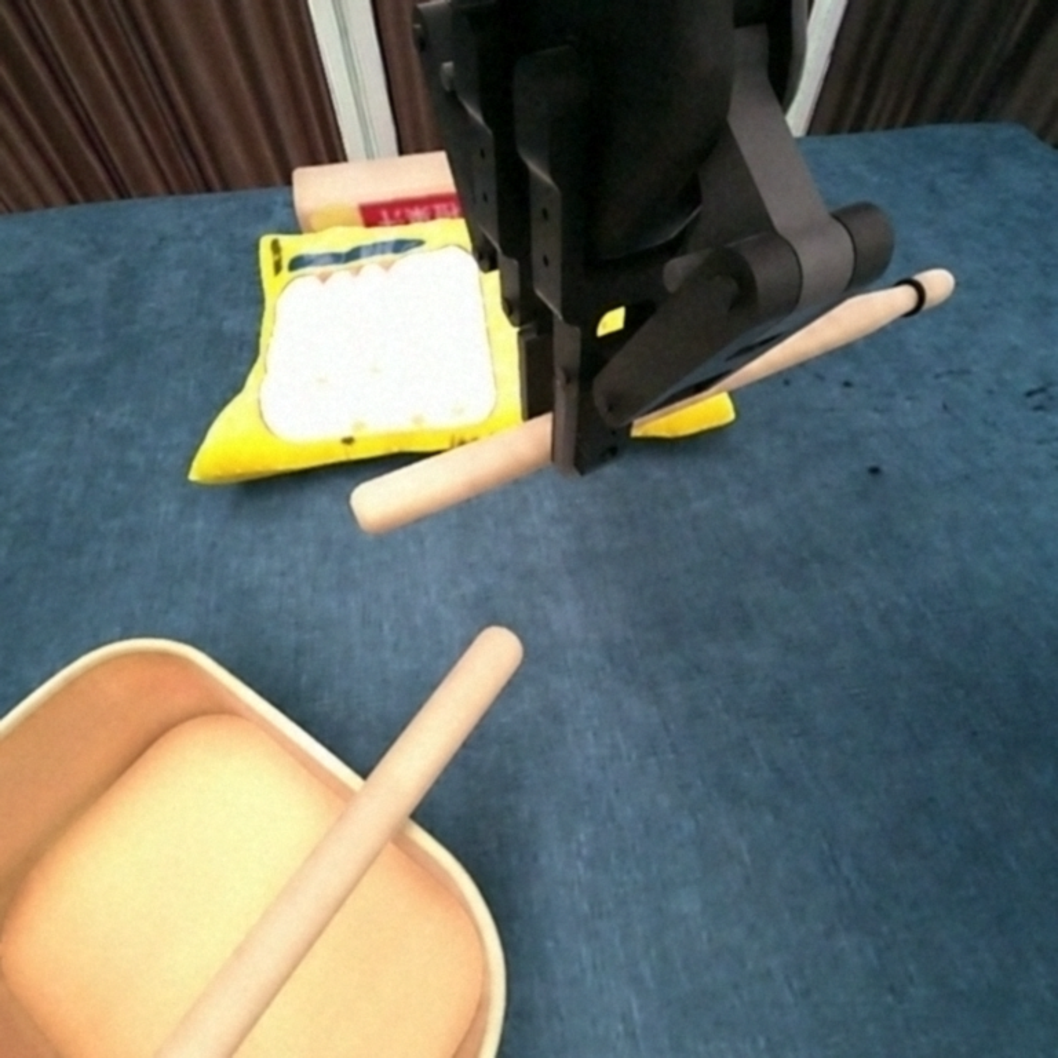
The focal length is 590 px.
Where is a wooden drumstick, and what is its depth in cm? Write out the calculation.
Pixel: (496, 469)
Edges: (448, 451), (466, 498)
Span in pixels = √((466 - 448)² + (498 - 451)²) = 50 px
True span ≈ 1.5 cm
Depth = focal length × true span / span in pixels = 590 × 1.5 / 50 = 17.7 cm
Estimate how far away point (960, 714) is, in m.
0.226
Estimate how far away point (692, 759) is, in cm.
21.9
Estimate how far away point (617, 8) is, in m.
0.080
